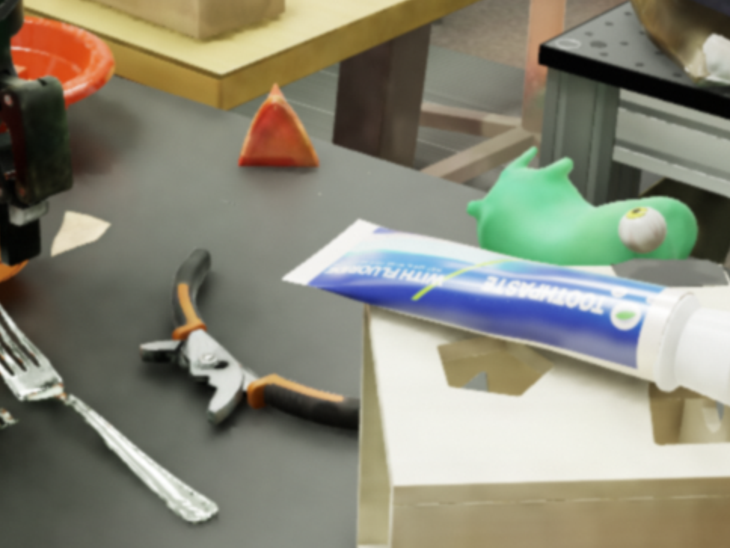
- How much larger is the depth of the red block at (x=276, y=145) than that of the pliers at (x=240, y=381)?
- 23.4 cm
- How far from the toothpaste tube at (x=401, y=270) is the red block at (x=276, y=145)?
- 44.6 cm
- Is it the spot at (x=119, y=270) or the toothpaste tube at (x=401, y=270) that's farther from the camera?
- the spot at (x=119, y=270)
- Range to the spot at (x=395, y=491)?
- 47.8 cm
